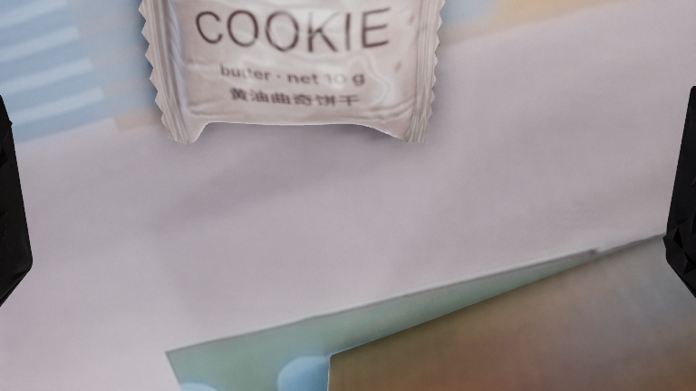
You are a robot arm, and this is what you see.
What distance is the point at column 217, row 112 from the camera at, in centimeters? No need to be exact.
About 15 centimeters.
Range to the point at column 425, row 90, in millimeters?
About 161 millimeters.
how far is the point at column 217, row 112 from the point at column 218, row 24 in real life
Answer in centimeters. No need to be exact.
About 2 centimeters.
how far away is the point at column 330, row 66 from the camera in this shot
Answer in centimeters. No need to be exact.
About 14 centimeters.
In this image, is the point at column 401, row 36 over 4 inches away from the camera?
Yes.
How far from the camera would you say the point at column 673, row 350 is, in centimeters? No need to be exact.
About 15 centimeters.
